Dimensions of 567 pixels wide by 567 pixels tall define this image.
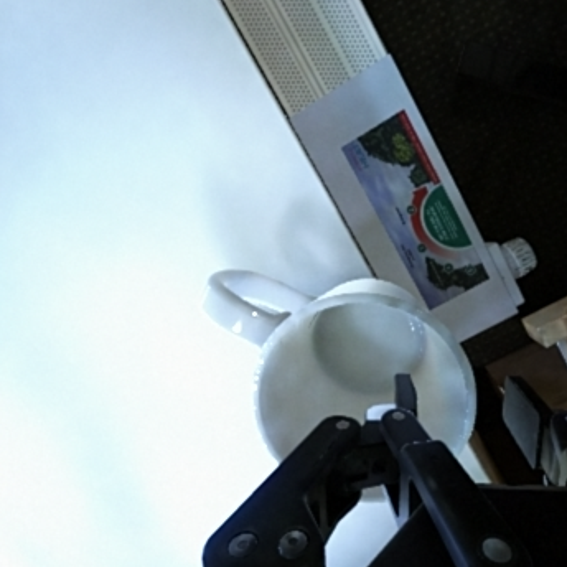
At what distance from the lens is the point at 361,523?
0.251m

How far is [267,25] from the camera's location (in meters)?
0.387

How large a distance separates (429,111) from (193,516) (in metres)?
0.969

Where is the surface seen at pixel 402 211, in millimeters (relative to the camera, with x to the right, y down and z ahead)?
(140, -77, 367)

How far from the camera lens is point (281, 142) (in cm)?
23.2

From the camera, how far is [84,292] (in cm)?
28.6

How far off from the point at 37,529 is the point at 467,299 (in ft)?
1.424

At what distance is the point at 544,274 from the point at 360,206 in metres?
0.785

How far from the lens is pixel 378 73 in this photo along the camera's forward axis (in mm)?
358

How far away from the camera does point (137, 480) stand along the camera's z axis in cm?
29.9

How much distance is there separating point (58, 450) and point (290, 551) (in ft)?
0.995

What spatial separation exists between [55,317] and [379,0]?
3.317ft

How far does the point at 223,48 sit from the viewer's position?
23.5 cm

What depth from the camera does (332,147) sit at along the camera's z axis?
1.252 ft

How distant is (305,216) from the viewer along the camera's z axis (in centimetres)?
23.4

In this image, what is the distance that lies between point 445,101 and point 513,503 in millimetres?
1020

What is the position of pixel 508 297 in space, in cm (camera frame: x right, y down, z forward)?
(25.8, 1.5, 34.3)

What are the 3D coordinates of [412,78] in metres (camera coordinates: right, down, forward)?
(0.356, -0.520, 0.876)

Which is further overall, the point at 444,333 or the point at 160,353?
the point at 160,353
